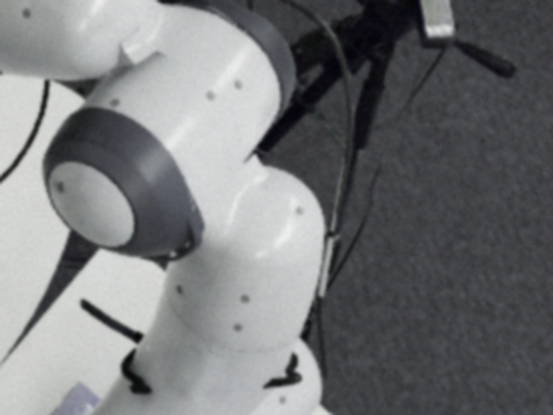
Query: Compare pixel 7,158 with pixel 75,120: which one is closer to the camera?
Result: pixel 75,120
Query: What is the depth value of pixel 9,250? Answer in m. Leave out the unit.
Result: 1.57
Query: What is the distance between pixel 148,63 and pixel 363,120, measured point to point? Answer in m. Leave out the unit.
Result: 0.83
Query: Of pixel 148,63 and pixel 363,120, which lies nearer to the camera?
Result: pixel 148,63
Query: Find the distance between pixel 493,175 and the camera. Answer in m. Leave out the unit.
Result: 2.93
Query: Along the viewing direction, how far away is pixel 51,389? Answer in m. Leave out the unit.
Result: 1.53
